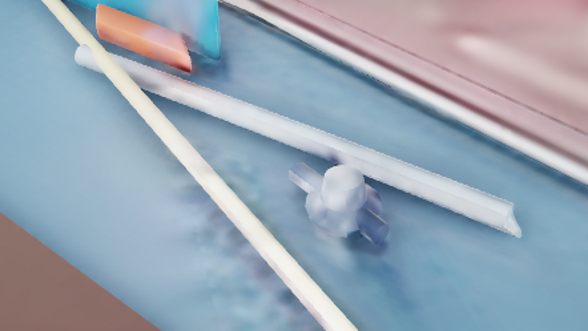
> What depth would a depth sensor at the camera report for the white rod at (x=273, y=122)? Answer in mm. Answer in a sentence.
The white rod at (x=273, y=122) has a depth from the camera of 264 mm.
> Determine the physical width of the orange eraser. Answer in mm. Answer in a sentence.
The orange eraser is roughly 12 mm across.
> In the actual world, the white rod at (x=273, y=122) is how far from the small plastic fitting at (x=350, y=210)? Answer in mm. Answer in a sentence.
The small plastic fitting at (x=350, y=210) lies at a distance from the white rod at (x=273, y=122) of about 46 mm.
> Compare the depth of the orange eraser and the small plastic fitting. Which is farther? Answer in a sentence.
Between the orange eraser and the small plastic fitting, the more distant from the lens is the orange eraser.
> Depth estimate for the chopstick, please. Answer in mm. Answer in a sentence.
The picture puts the chopstick at a depth of 227 mm.
